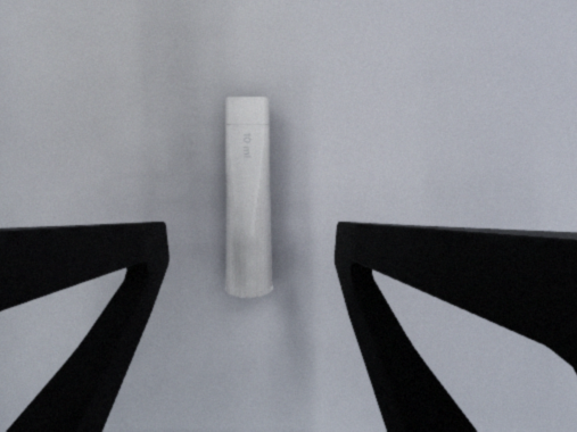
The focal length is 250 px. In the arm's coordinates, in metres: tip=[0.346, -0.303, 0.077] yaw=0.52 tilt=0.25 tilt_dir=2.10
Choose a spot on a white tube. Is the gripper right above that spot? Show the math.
White tube: at (250, 196)
Where the gripper would land: (254, 226)
Gap right in the image ≈ -0.001 m
Gap up in the image ≈ 0.014 m
Image right, in the arm's axes = (cos(yaw), sin(yaw)) = (cos(0.52), sin(0.52)) = (0.868, 0.497)
Image up, in the arm's axes = (-sin(yaw), cos(yaw)) = (-0.497, 0.868)
Move = gap right · image right + gap up · image up = -0.001 · (0.868, 0.497) + 0.014 · (-0.497, 0.868) = (-0.008, 0.012) m
Target = tip + move = (0.346, -0.303) + (-0.008, 0.012) = (0.338, -0.291) m
Distance to move = √((-0.008)² + 0.012²) = 0.014 m
Lined up (within 0.02 m)? 0.014 < 0.02, so yes
